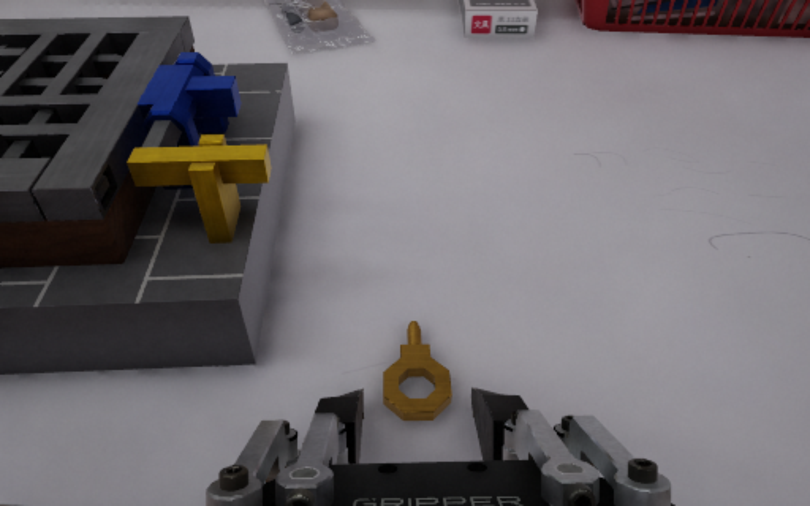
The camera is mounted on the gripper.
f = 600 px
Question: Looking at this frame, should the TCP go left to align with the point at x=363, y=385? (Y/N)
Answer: Y

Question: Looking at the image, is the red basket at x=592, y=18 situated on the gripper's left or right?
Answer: Right for the red basket at x=592, y=18.

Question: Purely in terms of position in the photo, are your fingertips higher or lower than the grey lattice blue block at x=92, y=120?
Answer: In the photo, the fingertips appear lower than the grey lattice blue block at x=92, y=120.

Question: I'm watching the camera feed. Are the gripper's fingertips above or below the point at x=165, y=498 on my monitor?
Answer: The gripper's fingertips appear above the point at x=165, y=498 in the camera image.

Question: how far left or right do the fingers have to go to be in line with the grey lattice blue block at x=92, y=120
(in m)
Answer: It's 0.128m left.

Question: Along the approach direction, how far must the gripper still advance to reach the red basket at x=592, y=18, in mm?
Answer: 268mm forward.

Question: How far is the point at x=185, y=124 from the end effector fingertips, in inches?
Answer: That's about 5.6in.

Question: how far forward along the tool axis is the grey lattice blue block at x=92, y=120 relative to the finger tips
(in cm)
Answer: About 1.8cm along the axis.

